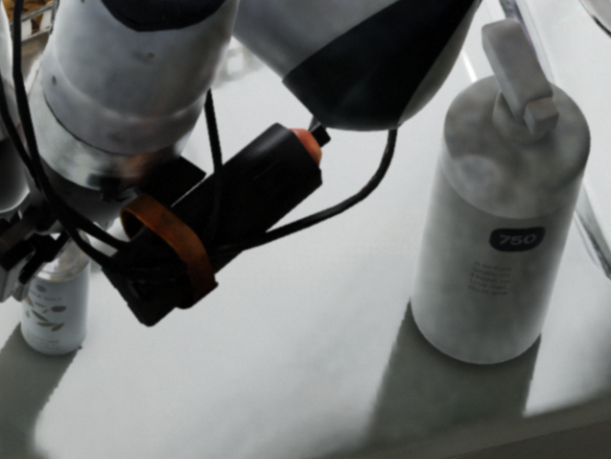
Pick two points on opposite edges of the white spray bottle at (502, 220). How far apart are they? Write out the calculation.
True size ≈ 8.3 cm
Edges: (428, 204), (567, 234)
Size in the image = √((567 - 428)² + (234 - 204)²) = 142 px
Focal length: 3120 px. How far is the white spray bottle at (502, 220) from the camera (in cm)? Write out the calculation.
Distance = focal length × true size / size in the image = 3120 × 8.3 / 142 = 182.4 cm
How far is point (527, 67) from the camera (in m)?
1.727
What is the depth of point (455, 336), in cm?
188.7
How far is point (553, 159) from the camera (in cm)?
175.0
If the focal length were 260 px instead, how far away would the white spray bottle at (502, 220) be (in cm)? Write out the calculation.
Distance = focal length × true size / size in the image = 260 × 8.3 / 142 = 15.2 cm
